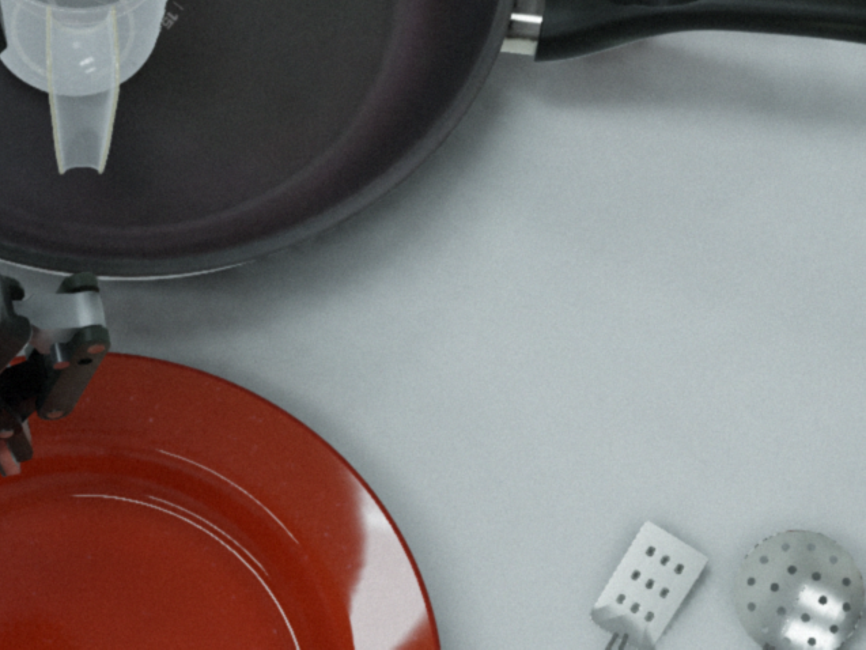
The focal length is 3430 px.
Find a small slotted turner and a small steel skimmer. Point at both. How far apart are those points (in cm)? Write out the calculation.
Small slotted turner: pixel (651, 601), depth ~ 129.2 cm
Small steel skimmer: pixel (794, 597), depth ~ 129.6 cm
Offset in the image plane ~ 5.4 cm
Depth offset = 129.6 - 129.2 = 0.4 cm
Total distance = sqrt(offset in the image plane**2 + depth offset**2) = sqrt(5.4**2 + 0.4**2) = 5.4 cm
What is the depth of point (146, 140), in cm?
135.3
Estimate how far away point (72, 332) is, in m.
1.09
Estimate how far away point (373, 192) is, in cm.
129.4
